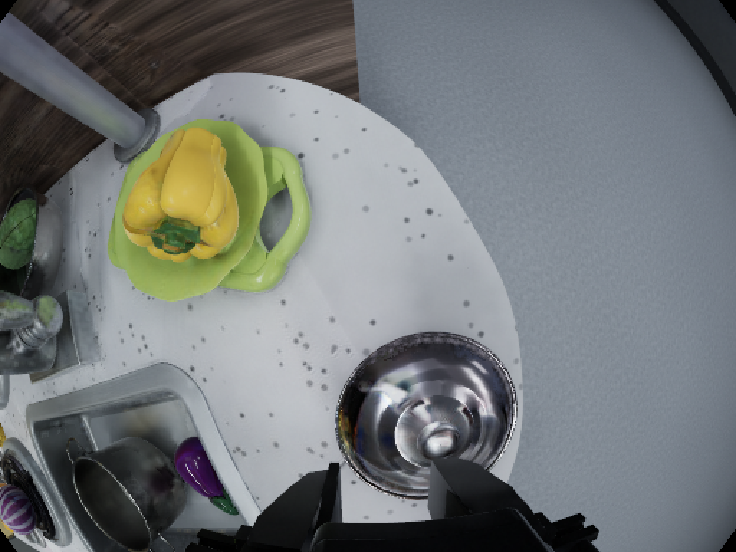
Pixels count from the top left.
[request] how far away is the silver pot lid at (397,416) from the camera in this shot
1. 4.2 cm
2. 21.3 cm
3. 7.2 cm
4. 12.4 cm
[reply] 4. 12.4 cm
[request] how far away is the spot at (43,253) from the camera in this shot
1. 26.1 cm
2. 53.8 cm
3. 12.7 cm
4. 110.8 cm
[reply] 3. 12.7 cm
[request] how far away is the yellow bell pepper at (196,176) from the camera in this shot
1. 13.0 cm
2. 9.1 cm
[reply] 2. 9.1 cm
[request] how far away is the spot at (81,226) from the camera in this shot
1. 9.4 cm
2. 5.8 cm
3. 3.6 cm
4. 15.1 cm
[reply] 4. 15.1 cm
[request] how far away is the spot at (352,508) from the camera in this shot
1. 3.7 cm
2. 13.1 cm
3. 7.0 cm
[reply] 2. 13.1 cm
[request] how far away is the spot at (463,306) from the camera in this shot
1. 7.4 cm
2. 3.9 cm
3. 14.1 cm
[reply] 3. 14.1 cm
